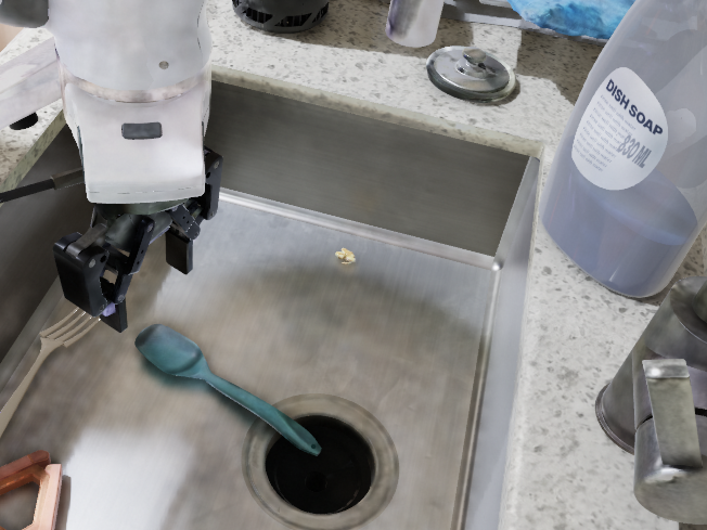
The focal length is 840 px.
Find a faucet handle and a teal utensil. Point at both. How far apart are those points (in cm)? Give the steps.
Faucet handle: at (669, 482), depth ≈ 41.5 cm
Teal utensil: at (177, 360), depth ≈ 71.3 cm
Offset in the image plane ≈ 28.7 cm
Depth offset = 71.3 − 41.5 = 29.8 cm
Total distance = √(offset in the image plane² + depth offset²) = √(28.7² + 29.8²) = 41.4 cm
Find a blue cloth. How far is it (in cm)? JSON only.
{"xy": [543, 2], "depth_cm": 69.6}
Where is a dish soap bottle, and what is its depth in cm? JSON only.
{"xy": [604, 177], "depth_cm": 56.4}
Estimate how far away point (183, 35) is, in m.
0.443
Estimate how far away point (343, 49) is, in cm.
78.4
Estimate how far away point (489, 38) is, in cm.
81.9
